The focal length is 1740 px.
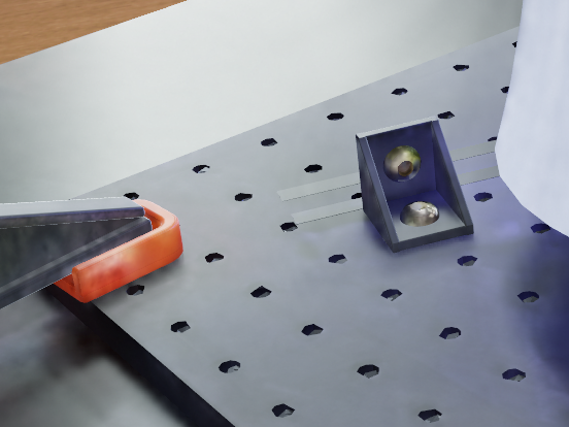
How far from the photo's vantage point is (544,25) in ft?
1.368

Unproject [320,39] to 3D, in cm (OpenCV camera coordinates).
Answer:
(1.3, -6.5, 65.1)

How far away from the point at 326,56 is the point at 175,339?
0.674 feet

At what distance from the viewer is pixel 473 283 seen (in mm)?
466

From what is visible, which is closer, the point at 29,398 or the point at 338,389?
the point at 338,389

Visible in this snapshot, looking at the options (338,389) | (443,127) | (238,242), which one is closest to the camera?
(338,389)

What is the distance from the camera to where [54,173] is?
579 millimetres

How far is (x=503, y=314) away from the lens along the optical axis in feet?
1.480

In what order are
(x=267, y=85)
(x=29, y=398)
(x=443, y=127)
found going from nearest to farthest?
(x=29, y=398) → (x=443, y=127) → (x=267, y=85)

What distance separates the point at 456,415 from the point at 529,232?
8.7 cm

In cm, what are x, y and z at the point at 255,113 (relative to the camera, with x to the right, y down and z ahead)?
(-1.0, -3.4, 60.1)

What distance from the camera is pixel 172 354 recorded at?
45.2cm

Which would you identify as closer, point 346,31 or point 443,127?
point 443,127

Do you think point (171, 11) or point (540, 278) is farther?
point (171, 11)

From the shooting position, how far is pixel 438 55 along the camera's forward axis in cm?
62.6

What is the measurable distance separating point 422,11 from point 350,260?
203 mm

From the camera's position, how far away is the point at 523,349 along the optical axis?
0.436 metres

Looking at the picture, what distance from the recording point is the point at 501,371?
42.8 centimetres

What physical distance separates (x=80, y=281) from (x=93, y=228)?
0.017 meters

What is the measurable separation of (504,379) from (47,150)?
0.739 ft

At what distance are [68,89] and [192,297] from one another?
0.185 metres

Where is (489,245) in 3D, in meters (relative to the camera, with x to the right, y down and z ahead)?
(0.056, 0.009, 0.482)

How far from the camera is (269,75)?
62.8cm
